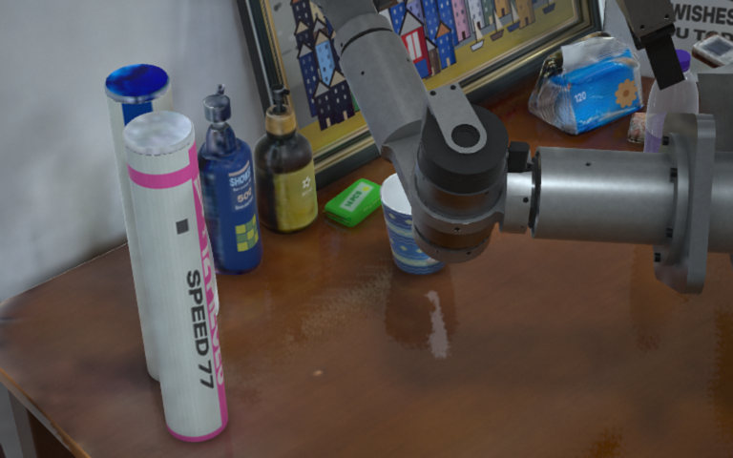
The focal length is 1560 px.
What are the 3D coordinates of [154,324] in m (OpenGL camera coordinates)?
(-0.219, -0.099, -1.609)

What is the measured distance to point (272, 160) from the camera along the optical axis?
6.286ft

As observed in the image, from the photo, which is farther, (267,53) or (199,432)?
(267,53)

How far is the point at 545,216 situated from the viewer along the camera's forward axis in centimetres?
134.4

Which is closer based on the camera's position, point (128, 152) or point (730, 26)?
point (128, 152)

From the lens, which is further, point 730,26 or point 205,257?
point 730,26

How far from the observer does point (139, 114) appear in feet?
5.08

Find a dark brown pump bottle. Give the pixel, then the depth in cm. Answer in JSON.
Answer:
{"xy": [283, 206], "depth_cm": 195.1}

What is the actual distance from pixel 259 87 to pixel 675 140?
2.451 feet

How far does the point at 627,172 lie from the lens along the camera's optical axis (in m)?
1.34

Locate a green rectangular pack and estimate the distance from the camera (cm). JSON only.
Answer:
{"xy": [356, 198], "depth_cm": 201.2}

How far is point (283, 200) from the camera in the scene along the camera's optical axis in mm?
1946

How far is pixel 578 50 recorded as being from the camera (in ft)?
7.00

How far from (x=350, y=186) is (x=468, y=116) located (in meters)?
0.72

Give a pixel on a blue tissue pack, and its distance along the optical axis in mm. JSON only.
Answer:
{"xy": [591, 85], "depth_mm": 2124}

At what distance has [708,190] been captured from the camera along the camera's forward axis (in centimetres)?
130.2

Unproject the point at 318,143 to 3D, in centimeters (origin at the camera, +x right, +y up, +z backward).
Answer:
(-6.4, 11.3, -205.5)

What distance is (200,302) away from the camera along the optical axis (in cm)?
158.6

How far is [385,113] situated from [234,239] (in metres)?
0.48

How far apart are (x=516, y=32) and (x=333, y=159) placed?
1.216ft
